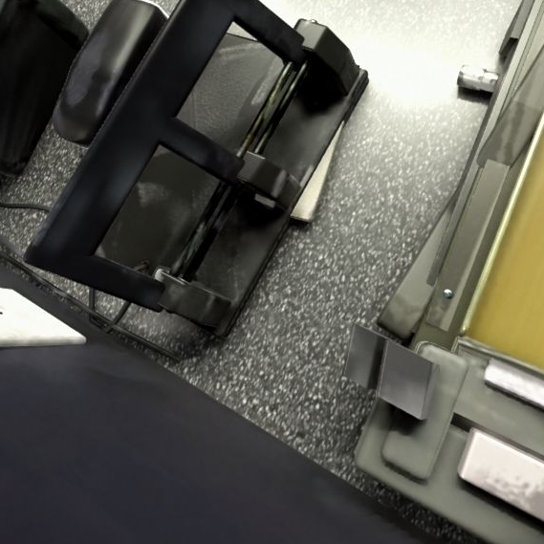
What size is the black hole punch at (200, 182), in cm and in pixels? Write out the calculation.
True span ~ 23.8 cm
Endpoints: (128, 301), (301, 18)
Span in the image = sqrt((301 - 128)**2 + (301 - 18)**2) = 332 px
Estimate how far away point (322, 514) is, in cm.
25.0
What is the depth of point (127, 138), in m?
0.28
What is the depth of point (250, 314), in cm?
36.0
